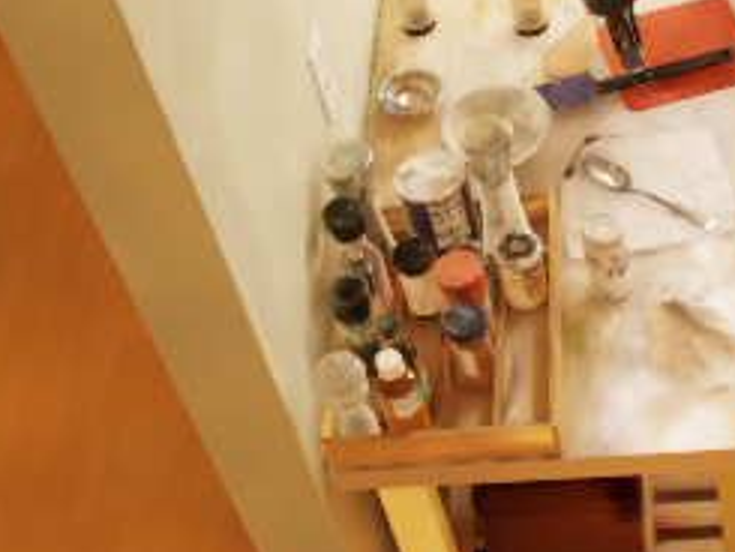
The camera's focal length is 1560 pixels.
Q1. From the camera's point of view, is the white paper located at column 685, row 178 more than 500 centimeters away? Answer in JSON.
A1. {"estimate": false}

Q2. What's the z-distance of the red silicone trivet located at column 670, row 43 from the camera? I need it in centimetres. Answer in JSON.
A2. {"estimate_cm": 212}

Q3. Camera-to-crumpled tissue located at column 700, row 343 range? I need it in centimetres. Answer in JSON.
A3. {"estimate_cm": 175}

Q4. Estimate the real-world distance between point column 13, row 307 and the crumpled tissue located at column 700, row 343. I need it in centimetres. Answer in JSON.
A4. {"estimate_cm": 200}

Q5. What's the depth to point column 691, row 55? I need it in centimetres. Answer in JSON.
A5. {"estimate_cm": 210}

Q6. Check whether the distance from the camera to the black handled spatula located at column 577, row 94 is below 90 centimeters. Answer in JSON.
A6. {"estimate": false}

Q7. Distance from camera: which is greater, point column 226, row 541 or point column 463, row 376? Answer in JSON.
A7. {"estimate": "point column 226, row 541"}

